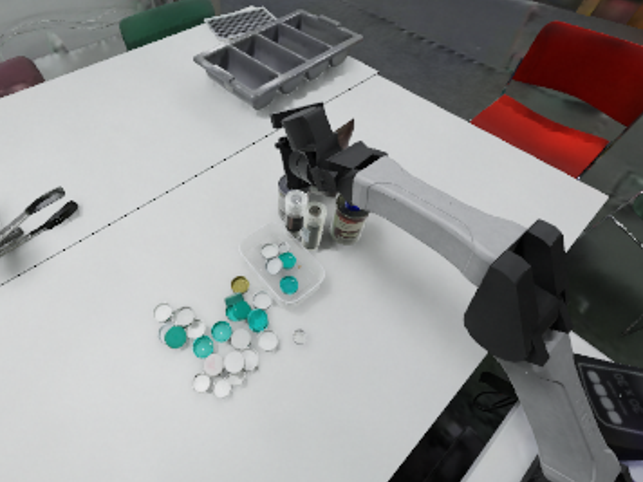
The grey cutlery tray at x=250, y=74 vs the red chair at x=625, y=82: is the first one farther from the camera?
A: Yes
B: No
B
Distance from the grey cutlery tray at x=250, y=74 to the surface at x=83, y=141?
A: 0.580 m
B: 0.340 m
A
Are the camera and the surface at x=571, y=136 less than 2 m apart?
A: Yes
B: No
A
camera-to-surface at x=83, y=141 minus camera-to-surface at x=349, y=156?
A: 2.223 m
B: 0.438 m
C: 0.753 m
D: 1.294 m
B
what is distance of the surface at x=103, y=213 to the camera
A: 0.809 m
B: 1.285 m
A
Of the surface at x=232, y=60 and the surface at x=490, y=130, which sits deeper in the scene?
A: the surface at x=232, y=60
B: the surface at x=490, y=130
B
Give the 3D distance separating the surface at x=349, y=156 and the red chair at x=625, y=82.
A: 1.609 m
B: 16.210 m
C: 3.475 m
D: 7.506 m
A
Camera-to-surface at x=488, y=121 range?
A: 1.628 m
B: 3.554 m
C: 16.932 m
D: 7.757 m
A
